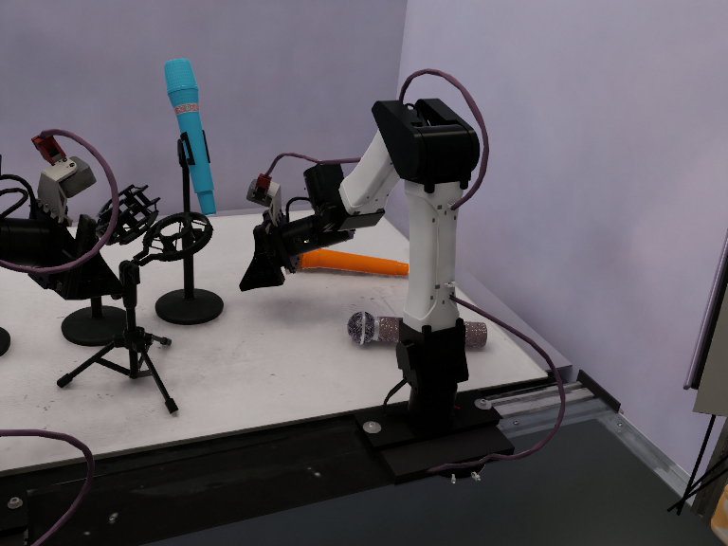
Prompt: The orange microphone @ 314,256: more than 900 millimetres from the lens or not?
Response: Yes.

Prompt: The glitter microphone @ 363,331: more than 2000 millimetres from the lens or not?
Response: No.

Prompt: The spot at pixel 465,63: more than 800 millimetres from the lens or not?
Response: Yes.

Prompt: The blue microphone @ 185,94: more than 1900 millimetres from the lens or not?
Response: No.

